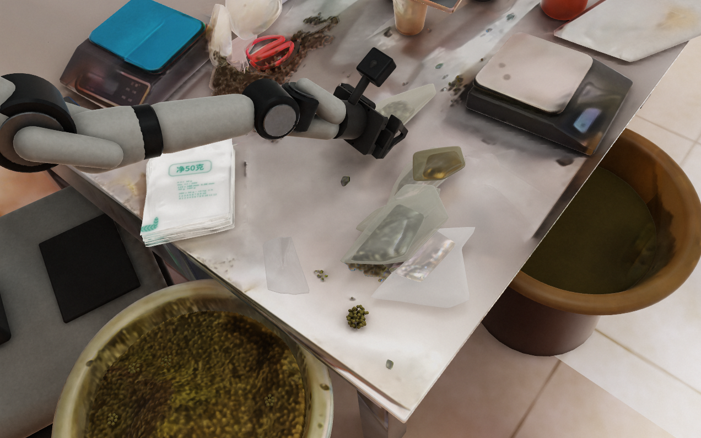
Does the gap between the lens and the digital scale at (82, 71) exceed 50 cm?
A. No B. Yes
B.
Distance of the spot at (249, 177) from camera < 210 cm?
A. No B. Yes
B.
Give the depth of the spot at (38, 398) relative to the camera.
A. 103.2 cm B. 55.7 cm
A.
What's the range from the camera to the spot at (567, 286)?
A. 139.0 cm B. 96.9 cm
B.
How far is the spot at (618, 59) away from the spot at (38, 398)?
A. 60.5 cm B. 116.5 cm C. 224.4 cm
B.
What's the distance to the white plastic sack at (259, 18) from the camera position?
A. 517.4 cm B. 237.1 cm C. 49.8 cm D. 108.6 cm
D.
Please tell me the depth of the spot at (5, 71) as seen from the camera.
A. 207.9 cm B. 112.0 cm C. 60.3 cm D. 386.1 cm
B.
